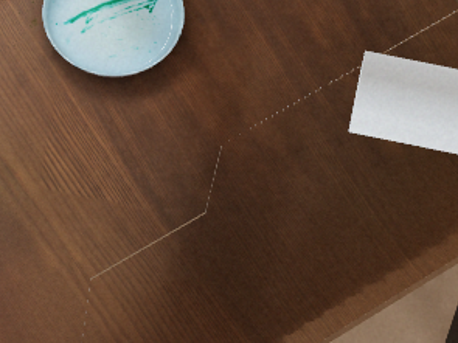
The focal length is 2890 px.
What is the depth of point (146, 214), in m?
3.683
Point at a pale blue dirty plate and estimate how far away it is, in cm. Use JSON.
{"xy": [97, 22], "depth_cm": 380.1}
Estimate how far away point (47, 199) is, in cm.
367.6
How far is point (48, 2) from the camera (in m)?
3.796
